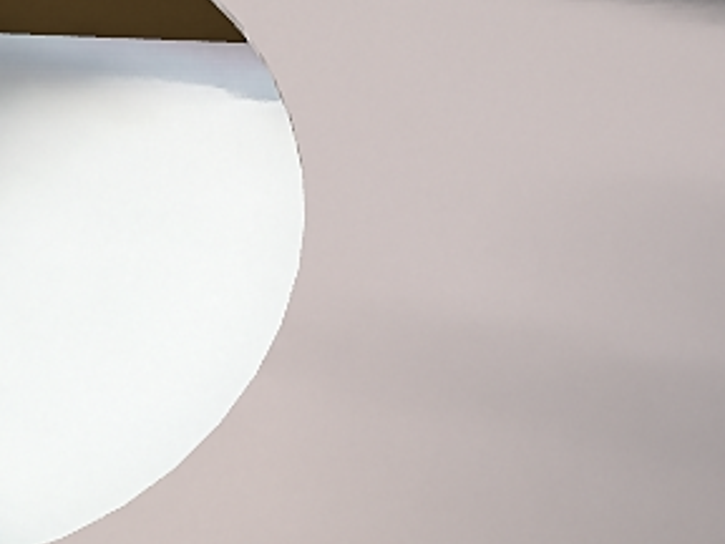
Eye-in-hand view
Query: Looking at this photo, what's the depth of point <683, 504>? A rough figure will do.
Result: about 5 in
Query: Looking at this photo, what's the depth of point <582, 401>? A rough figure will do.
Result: about 5 in
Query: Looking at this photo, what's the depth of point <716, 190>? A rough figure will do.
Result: about 5 in
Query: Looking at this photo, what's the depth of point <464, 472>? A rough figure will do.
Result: about 5 in
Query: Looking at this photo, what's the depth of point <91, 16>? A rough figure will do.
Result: about 7 in
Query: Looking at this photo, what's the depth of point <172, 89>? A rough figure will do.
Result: about 7 in
